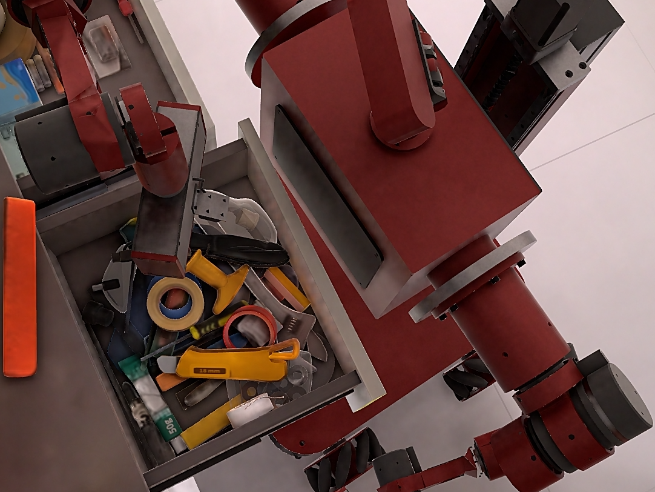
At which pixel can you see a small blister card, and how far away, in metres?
(104, 40), 1.217 metres

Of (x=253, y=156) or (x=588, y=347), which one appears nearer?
(x=253, y=156)

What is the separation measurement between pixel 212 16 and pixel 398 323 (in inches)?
39.90

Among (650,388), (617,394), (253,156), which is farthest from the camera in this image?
(650,388)

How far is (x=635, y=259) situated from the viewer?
2118 mm

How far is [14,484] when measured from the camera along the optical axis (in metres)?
0.94

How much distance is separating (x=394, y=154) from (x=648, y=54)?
5.303 ft

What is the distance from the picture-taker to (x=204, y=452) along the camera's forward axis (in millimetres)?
994

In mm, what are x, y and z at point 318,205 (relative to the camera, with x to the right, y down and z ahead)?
(-12, -53, 1084)

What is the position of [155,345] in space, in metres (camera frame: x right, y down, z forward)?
(-0.225, 0.130, 1.100)

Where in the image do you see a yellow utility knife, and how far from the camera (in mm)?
(264, 361), 1072 mm

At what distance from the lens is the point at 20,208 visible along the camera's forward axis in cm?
98.9

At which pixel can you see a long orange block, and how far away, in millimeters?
[16, 353], 941 millimeters

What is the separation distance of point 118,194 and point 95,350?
211mm

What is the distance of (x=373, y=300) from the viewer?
3.667 feet

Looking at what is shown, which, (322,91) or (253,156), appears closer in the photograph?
(322,91)

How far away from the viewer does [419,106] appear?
756mm

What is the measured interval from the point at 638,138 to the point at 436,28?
0.61 meters

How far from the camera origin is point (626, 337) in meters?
2.06

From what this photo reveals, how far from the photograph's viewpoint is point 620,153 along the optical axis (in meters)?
2.19
